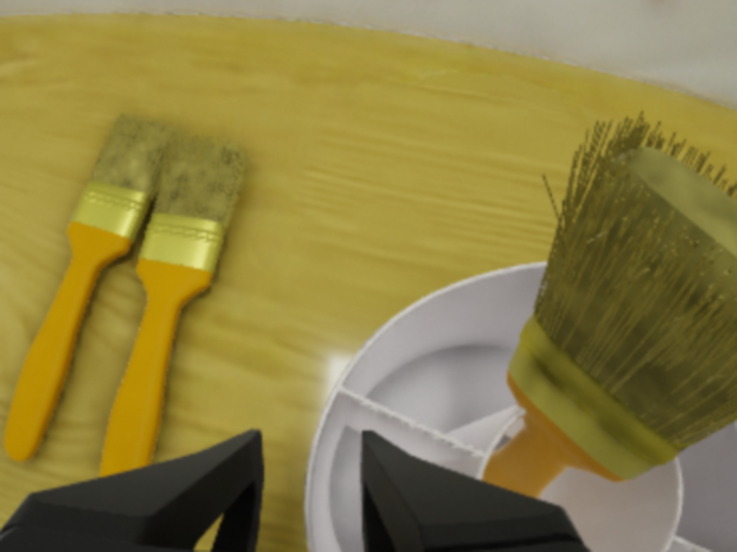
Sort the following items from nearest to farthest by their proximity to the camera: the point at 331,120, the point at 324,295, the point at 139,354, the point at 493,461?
the point at 493,461 < the point at 139,354 < the point at 324,295 < the point at 331,120

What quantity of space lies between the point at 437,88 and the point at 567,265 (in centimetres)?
23.2

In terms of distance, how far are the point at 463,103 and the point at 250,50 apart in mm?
123

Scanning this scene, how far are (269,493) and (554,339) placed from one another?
0.163 meters

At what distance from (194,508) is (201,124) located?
0.778 feet

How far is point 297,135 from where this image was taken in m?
0.271

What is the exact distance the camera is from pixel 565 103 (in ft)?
0.928

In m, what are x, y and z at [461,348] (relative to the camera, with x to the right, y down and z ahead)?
(0.038, 0.030, 0.226)

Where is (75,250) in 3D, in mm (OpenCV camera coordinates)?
(-137, -11, 235)

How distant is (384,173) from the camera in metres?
0.264

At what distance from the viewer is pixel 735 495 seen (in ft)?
0.415

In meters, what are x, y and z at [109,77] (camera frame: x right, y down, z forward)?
(-0.150, -0.115, 0.283)

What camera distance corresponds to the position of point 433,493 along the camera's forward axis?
7.2 cm

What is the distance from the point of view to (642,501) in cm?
12.3

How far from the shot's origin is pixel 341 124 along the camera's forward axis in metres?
0.273

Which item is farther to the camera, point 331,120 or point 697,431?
point 331,120

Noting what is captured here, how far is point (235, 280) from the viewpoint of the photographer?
244 mm

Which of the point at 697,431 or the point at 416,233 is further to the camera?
the point at 416,233

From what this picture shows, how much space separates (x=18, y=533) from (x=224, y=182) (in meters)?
0.211

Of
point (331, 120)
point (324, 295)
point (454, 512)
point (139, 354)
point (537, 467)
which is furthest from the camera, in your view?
point (331, 120)

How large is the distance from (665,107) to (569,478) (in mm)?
228

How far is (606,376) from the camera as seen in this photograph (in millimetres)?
82

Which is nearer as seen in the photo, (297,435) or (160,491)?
(160,491)
